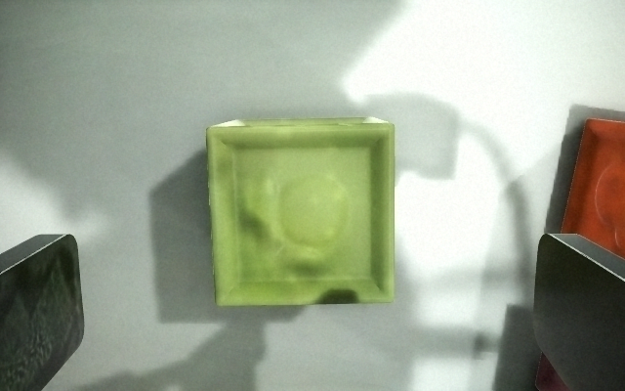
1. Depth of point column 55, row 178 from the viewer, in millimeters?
209 millimeters.
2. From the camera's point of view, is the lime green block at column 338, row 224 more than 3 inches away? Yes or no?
Yes.
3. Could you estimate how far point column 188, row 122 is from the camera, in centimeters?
20.5 centimeters.
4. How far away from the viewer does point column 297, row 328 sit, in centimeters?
21.9 centimeters.
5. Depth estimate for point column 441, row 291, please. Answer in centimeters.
21.6 centimeters.
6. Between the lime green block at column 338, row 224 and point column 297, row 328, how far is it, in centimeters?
7.8 centimeters.
